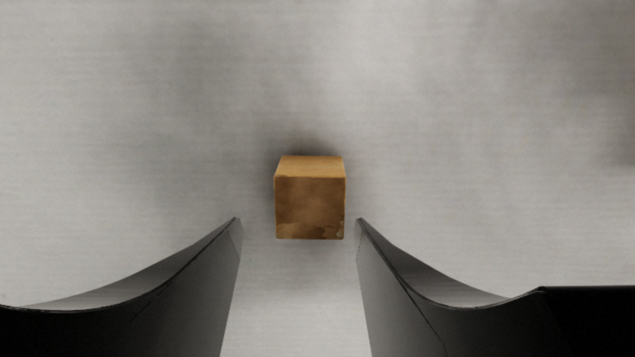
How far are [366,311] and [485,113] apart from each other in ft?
0.334

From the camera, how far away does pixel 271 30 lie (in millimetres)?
143

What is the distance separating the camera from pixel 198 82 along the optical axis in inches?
5.94

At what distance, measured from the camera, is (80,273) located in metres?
0.188

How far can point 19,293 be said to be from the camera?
19.3cm

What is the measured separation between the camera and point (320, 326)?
0.651 feet

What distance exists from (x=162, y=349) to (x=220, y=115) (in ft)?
0.341

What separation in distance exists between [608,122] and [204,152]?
0.613 ft

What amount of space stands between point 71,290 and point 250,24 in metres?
0.176

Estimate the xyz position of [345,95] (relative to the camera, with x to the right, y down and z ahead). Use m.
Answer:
(0.012, -0.037, 0.152)

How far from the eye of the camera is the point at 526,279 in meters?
0.185

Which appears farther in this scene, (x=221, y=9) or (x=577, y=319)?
(x=221, y=9)

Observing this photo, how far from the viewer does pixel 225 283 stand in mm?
124

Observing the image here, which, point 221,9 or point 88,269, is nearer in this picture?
point 221,9

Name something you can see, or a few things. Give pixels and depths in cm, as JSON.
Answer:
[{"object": "wood cube", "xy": [321, 210], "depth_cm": 14.0}]

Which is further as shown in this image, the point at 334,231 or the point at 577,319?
the point at 334,231

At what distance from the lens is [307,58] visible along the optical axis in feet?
0.482

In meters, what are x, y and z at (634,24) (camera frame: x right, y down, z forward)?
(0.131, -0.064, 0.141)
